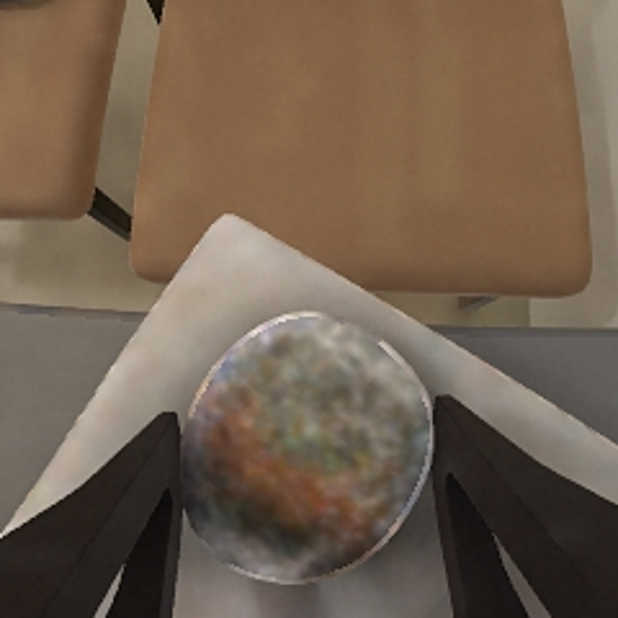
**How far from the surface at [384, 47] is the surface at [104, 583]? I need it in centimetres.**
55.7 cm.

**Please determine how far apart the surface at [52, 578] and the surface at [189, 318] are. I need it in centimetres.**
7.8 cm.

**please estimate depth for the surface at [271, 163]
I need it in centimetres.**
52.5 cm.

